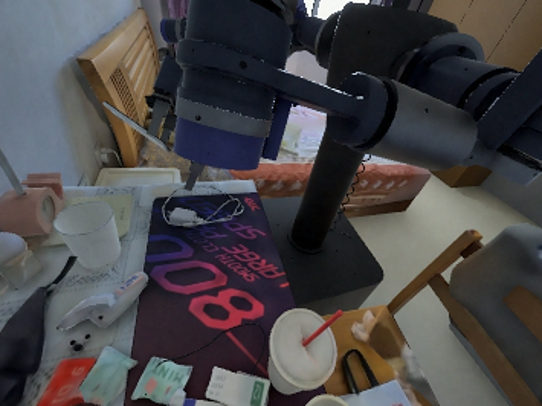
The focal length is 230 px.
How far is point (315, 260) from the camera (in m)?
1.014
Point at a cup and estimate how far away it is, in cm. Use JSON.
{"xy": [313, 356], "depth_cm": 32.7}
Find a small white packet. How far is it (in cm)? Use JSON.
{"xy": [220, 383], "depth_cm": 34.6}
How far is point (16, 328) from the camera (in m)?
0.350
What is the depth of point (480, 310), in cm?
59.7
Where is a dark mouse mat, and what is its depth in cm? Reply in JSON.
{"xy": [235, 270], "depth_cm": 52.9}
